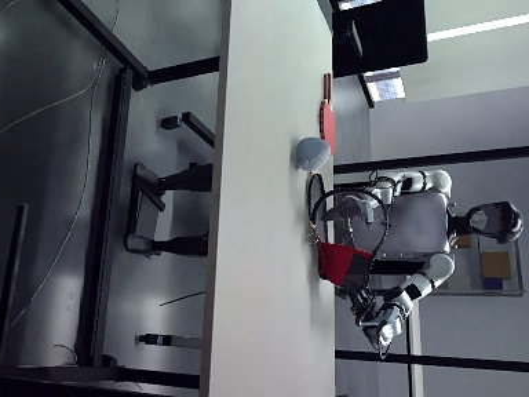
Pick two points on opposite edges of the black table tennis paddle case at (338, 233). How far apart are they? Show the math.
True size ≈ 17.5 cm
Endpoints: (308, 223), (379, 247)
Size in pixels = √((379 − 308)² + (247 − 223)²) = 75 px
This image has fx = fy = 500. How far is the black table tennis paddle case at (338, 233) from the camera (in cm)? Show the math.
Depth = focal length × true size / size in pixels = 500 × 17.5 / 75 = 116.7 cm
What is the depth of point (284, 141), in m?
1.13
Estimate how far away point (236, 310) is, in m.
0.82
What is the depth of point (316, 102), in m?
1.43
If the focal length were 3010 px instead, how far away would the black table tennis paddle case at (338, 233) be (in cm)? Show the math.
Depth = focal length × true size / size in pixels = 3010 × 17.5 / 75 = 702.3 cm
